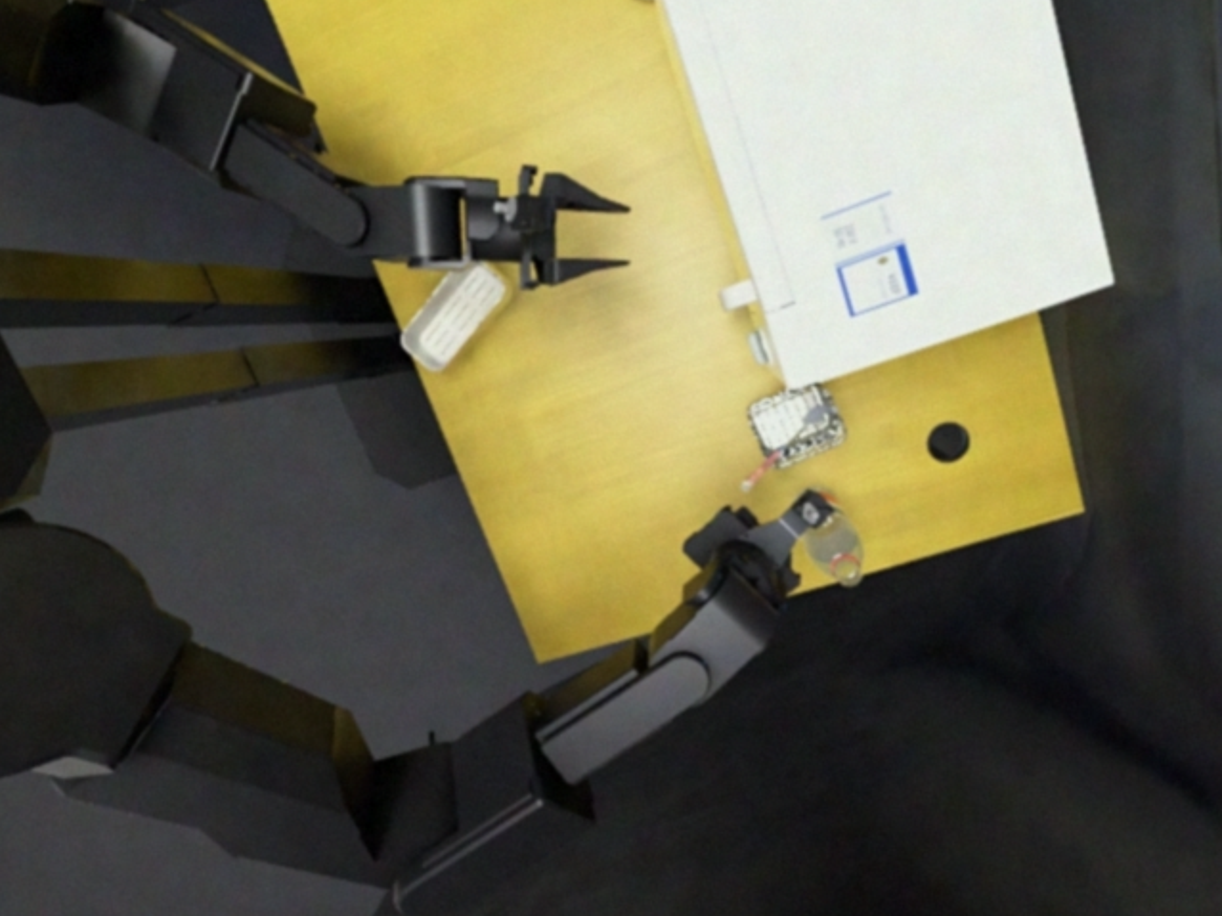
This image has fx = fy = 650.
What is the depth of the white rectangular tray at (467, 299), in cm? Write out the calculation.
Real span ~ 16.2 cm
Edges: (417, 359), (496, 268)
Span in pixels = sqrt((496 - 417)**2 + (359 - 268)**2) = 121 px
Distance from the camera = focal length * real span / span in pixels = 650 * 16.2 / 121 = 87.0 cm
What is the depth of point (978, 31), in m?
0.547
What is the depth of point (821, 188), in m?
0.583
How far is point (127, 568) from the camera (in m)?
0.363
